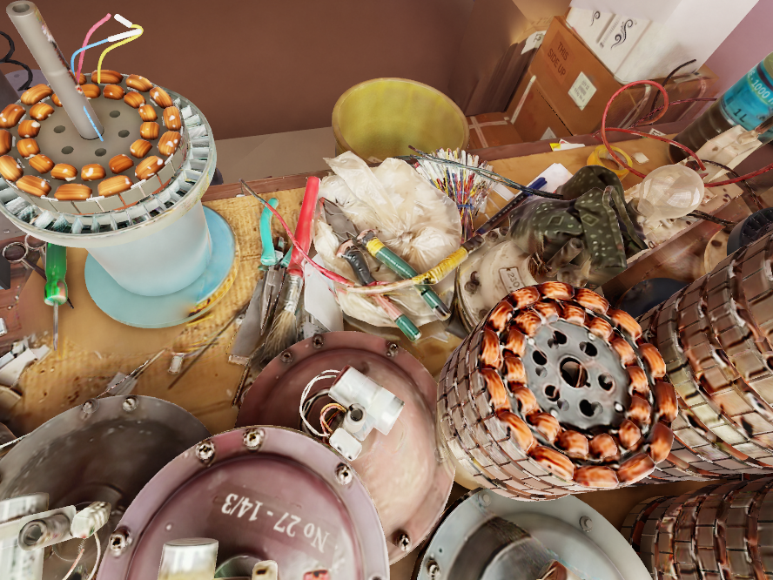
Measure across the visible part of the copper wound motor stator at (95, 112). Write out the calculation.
Actual size ~ 12.1 cm
Edges: (14, 102), (186, 125)
Size in the image = sqrt((186 - 14)**2 + (125 - 102)**2) = 174 px
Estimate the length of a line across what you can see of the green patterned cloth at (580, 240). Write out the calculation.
Actual size ~ 9.0 cm
Edges: (556, 199), (606, 282)
Size in the image = sqrt((606 - 556)**2 + (282 - 199)**2) = 97 px
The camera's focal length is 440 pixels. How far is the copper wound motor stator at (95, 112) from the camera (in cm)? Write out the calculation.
Depth = focal length * actual size / size in the image = 440 * 12.1 / 174 = 30.6 cm
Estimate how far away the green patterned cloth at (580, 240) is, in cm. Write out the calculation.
Depth = focal length * actual size / size in the image = 440 * 9.0 / 97 = 40.8 cm
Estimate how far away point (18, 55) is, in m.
1.664
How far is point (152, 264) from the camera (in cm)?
37.7
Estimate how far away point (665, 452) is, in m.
0.243
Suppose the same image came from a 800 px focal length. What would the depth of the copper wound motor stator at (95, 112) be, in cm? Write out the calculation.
Depth = focal length * actual size / size in the image = 800 * 12.1 / 174 = 55.6 cm
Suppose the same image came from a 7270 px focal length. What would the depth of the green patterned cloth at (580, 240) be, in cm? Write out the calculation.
Depth = focal length * actual size / size in the image = 7270 * 9.0 / 97 = 674.5 cm
